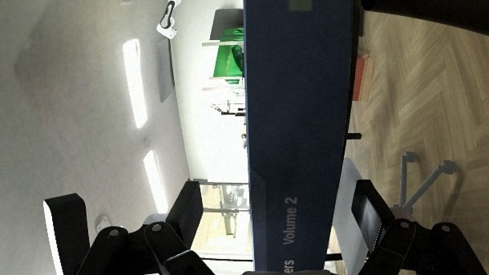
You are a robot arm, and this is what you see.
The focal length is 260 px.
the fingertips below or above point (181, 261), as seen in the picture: above
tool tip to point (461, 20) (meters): 0.17
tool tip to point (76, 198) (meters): 0.21
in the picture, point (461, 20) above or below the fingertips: above
